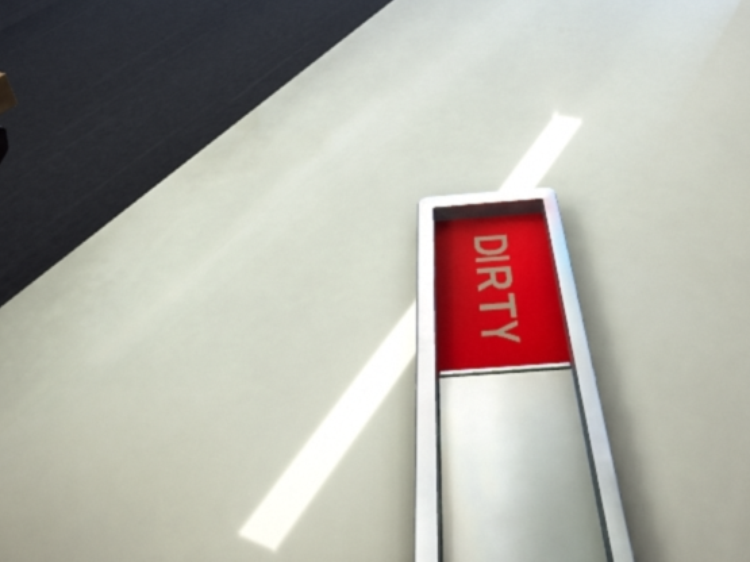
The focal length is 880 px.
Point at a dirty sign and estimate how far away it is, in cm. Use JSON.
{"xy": [516, 493], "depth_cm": 21.9}
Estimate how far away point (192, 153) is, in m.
2.15
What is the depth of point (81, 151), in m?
2.21
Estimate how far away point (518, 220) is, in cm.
31.5
